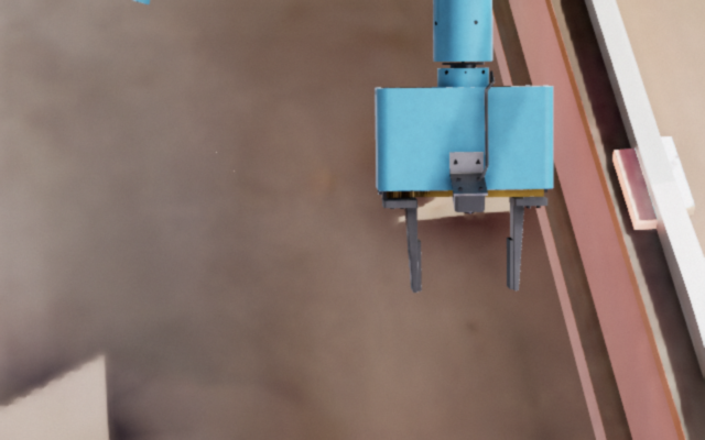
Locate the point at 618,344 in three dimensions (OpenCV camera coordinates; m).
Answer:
(0.256, 0.120, 1.656)

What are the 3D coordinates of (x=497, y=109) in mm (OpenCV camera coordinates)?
(116, -89, 1379)

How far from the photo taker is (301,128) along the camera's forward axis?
273.2 cm

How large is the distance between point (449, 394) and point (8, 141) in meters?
0.831

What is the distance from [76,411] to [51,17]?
80.3 centimetres

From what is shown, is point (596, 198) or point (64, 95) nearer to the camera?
point (596, 198)

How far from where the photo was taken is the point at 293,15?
289.7 centimetres

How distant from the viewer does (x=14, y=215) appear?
2.616m

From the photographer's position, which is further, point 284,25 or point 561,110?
point 284,25

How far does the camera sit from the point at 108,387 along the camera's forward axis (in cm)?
241.3

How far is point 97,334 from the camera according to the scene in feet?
8.109

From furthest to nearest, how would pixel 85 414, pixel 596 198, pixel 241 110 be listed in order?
pixel 241 110 → pixel 85 414 → pixel 596 198

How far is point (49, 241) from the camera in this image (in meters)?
2.583

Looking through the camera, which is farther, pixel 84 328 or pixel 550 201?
pixel 84 328

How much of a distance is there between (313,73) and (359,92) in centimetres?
8.8

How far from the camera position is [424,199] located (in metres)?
2.635

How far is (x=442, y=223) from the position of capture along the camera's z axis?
2.604 meters

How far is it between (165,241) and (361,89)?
1.421 ft

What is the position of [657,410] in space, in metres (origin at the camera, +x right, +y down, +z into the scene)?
(0.271, 0.170, 1.534)

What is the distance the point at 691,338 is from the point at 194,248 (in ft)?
4.028

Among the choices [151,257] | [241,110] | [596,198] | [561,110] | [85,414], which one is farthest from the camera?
[241,110]

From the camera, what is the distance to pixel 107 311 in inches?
98.36

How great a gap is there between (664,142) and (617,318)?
0.584 ft
